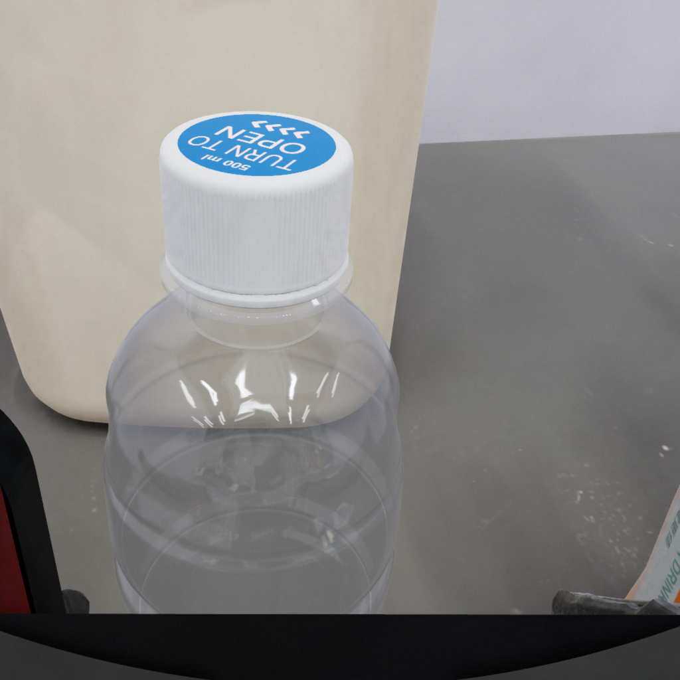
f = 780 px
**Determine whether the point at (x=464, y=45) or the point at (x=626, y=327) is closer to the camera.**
The point at (x=626, y=327) is nearer.

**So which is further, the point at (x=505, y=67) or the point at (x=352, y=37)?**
Farther: the point at (x=505, y=67)

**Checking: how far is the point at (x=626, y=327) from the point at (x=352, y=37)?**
Close to 27.5cm.

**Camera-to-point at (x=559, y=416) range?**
Somewhere near 39.0cm.

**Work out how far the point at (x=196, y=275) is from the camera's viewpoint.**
12.1cm from the camera.

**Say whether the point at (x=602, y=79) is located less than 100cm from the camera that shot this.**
yes

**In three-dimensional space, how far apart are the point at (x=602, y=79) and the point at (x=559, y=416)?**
Straight line: 39.5cm.

